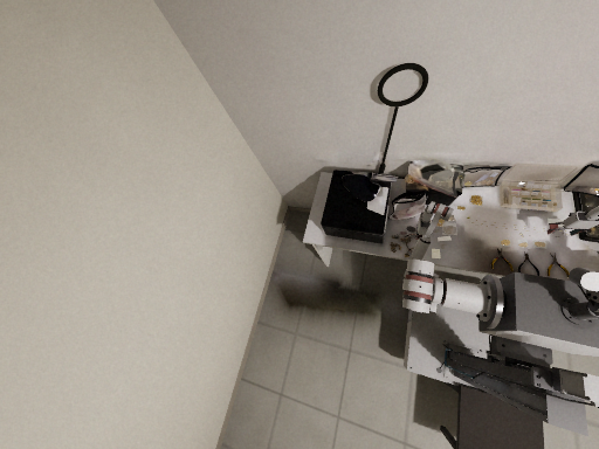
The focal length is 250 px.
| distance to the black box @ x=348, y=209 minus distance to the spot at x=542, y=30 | 0.66 m |
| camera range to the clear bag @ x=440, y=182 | 1.30 m |
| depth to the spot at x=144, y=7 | 0.94 m |
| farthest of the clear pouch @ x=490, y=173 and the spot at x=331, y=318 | The spot at x=331, y=318 |
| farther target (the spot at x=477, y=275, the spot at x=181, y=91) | The spot at x=477, y=275 |
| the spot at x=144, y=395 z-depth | 1.19 m |
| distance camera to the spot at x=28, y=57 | 0.68 m |
